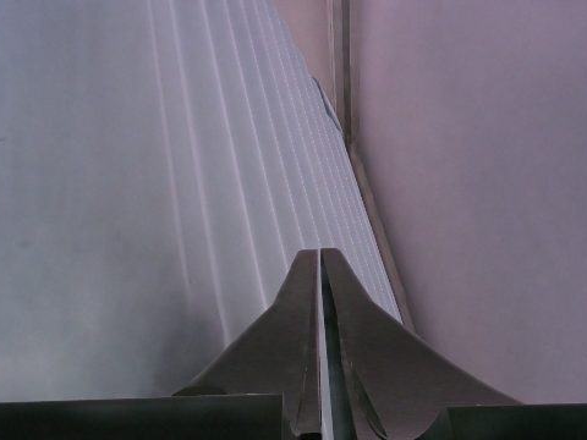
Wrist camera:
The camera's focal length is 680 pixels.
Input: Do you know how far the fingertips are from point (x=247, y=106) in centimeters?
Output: Distance is 13.0cm.
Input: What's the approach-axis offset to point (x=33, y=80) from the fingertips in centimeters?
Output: 2.5cm ahead.
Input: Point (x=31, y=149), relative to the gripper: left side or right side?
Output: I'd say left.
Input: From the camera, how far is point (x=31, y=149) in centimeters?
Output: The camera is 12.5cm from point (x=31, y=149).
